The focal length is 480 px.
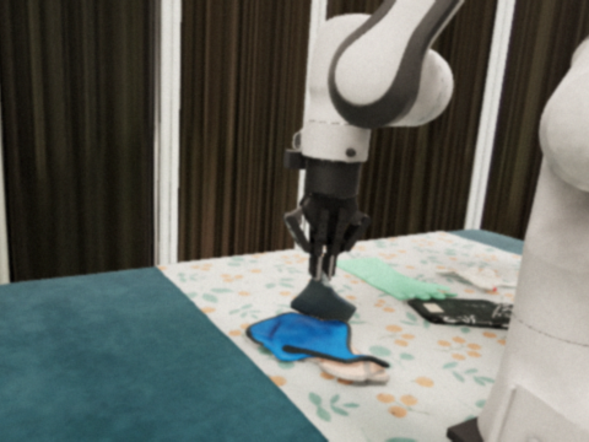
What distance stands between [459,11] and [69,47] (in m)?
1.245

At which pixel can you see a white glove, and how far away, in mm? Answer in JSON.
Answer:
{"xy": [482, 278], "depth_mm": 1058}

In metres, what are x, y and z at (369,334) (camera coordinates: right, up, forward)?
(0.118, -0.179, 0.762)

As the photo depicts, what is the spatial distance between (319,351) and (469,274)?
0.520m

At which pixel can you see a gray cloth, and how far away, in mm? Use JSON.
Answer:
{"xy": [319, 301], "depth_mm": 740}

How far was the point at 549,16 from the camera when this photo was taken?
1703 mm

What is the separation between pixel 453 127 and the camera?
1.736 metres

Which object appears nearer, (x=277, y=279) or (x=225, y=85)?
(x=277, y=279)

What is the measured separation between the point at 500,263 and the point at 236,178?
2.445 ft

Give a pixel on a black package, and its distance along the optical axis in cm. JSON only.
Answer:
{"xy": [474, 318], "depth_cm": 82.6}

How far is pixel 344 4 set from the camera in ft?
5.331

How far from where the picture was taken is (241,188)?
1.439 meters

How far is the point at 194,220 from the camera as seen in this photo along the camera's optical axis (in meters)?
1.285

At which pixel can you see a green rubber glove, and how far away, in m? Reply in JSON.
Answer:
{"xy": [362, 269], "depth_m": 1.066}

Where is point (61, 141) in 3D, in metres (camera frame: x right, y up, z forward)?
(-0.578, 0.197, 1.190)

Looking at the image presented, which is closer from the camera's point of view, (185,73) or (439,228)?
(185,73)

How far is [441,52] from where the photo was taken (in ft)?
5.499

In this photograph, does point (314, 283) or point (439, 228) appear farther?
point (439, 228)

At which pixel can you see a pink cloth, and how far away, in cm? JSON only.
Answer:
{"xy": [334, 367], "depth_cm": 63.8}

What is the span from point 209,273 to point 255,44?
731 millimetres

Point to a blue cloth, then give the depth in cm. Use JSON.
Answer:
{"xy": [311, 332], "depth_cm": 71.1}

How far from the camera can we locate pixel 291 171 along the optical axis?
167.5 centimetres

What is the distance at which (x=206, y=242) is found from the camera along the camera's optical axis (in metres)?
1.345
